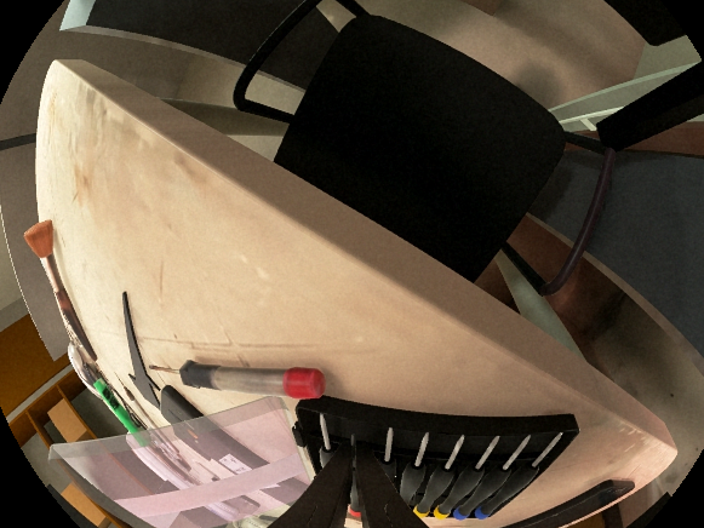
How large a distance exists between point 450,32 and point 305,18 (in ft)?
1.588

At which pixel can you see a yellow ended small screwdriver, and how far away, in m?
(445, 472), 0.090 m

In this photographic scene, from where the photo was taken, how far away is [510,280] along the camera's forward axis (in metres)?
0.494

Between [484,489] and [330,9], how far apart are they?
1.023 meters

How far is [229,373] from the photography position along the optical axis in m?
0.102

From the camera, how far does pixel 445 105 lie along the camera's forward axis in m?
0.269

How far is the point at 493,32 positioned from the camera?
1.562ft

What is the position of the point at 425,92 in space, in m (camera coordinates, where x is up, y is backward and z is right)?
(0.204, -0.269, 0.087)

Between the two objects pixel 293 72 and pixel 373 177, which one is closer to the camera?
pixel 373 177

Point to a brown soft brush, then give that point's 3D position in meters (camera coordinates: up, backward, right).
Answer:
[73,317], at (-0.070, -0.203, -0.346)

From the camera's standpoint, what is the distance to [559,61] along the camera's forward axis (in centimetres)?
44.4

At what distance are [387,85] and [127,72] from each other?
96.5 centimetres

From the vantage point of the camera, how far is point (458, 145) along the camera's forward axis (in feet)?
0.928

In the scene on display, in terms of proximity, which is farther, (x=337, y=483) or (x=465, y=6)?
(x=465, y=6)

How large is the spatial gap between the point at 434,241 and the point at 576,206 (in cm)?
21.1

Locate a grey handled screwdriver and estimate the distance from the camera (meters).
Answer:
[281, 379], 0.091 meters

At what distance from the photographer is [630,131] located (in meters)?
0.137

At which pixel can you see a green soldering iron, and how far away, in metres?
[108,397], 0.266 metres

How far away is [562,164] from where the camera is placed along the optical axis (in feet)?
1.118

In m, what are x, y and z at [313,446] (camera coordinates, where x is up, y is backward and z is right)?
(-0.092, -0.115, -0.020)

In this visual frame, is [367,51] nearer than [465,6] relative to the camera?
Yes
